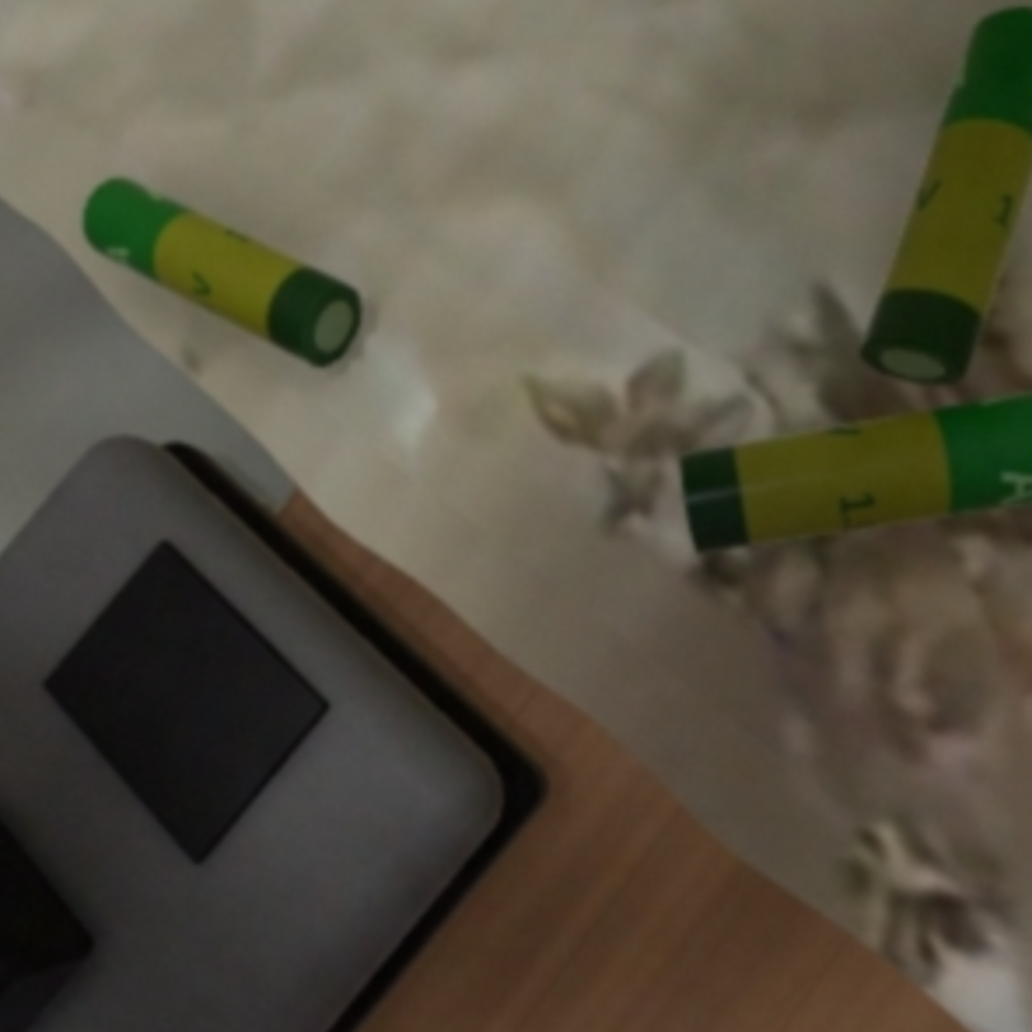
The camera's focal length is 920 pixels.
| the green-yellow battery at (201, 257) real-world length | 5.1cm |
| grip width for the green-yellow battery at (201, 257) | 1.4cm |
